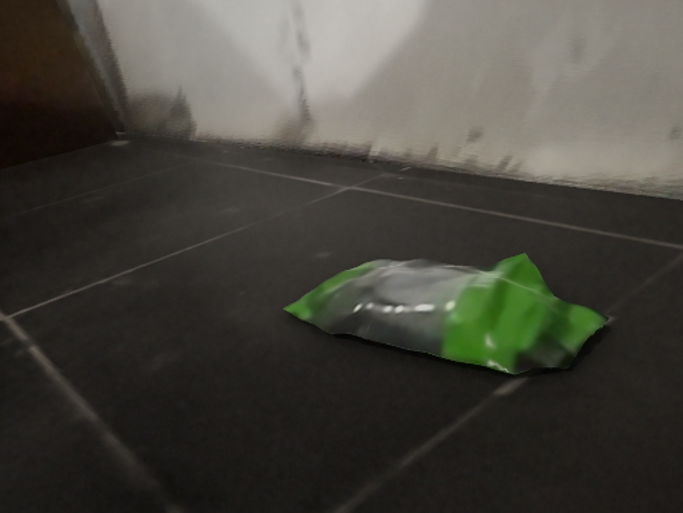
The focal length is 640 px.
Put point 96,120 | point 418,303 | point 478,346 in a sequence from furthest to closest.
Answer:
point 96,120 > point 418,303 > point 478,346

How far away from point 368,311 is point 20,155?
43.54 inches

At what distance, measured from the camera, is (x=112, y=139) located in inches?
54.09

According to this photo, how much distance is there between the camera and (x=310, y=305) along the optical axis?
0.450 metres

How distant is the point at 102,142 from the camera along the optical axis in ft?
4.463

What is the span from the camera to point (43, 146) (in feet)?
4.243

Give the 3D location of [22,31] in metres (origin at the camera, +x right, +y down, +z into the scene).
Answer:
(-0.659, -0.464, 1.312)

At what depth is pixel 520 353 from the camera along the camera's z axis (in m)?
0.350

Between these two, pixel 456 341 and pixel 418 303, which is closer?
pixel 456 341

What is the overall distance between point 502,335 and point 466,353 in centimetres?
2.2

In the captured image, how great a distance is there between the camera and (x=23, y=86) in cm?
129.4

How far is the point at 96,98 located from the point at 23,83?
143 millimetres

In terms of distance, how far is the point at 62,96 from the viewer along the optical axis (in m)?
1.332

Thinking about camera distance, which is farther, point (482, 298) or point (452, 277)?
point (452, 277)

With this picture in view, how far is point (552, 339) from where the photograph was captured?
0.354 m

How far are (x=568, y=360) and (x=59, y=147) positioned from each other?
1.226m

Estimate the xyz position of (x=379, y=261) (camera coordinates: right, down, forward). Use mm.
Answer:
(28, 3, 468)
